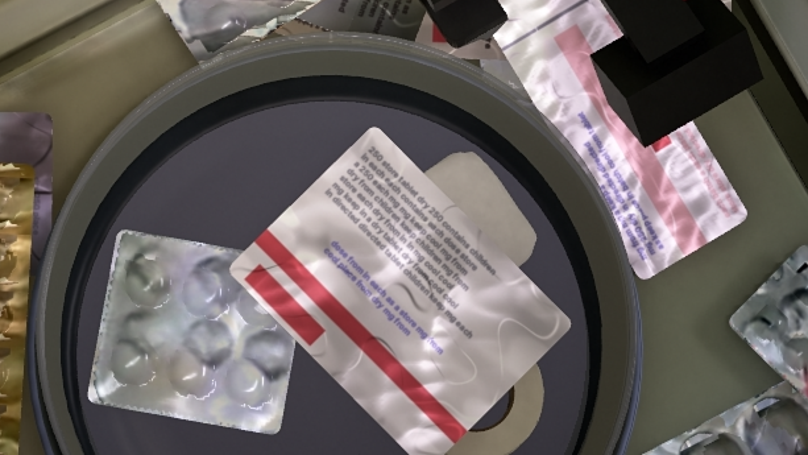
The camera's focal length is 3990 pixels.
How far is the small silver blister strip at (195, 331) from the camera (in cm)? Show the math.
Actual span ≈ 6.4 cm
Edge pixels: (102, 315), (293, 348)
Apparent span = sqrt((293 - 102)^2 + (348 - 315)^2) = 194 px
Distance = focal length * actual span / apparent span = 3990 * 6.4 / 194 = 131.6 cm
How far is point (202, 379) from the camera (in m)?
1.304
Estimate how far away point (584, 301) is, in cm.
131.8
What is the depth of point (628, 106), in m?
1.185
